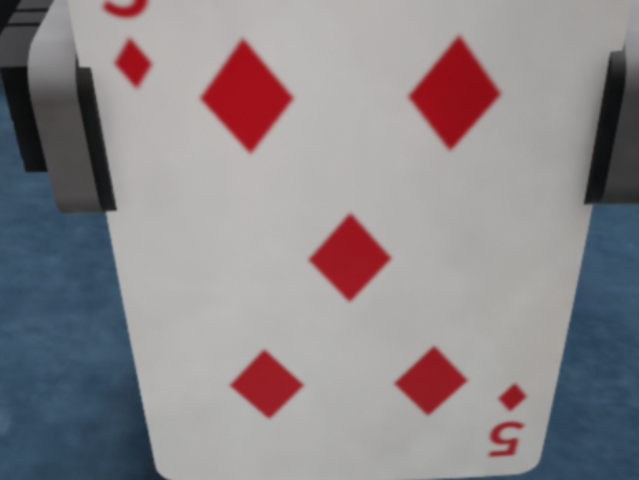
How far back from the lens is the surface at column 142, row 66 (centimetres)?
9.9 centimetres

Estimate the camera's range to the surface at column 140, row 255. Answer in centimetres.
11.5 centimetres

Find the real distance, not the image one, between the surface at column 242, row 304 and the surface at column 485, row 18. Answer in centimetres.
4.7 centimetres

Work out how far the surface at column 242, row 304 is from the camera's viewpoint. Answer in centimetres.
11.9 centimetres

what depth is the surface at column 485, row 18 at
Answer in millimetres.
96 millimetres

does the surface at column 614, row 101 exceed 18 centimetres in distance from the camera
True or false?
False

